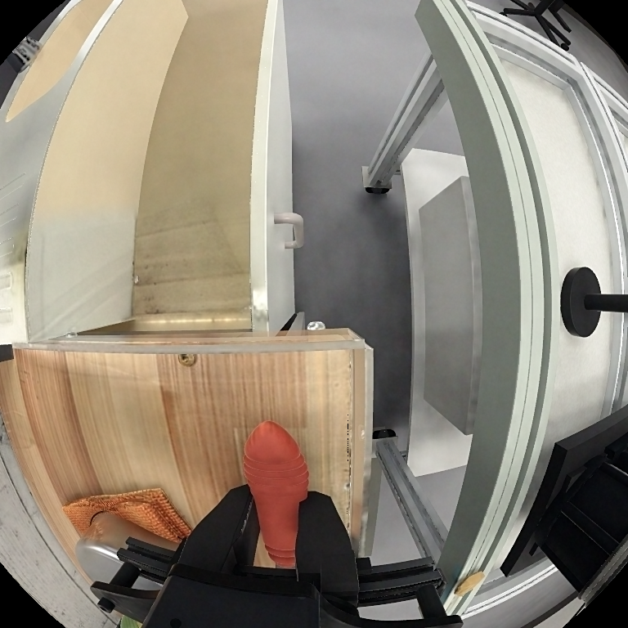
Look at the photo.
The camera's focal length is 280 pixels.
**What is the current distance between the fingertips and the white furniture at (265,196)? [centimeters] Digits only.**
17.6

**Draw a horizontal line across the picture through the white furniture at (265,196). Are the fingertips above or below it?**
below

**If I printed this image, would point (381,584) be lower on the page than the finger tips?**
yes

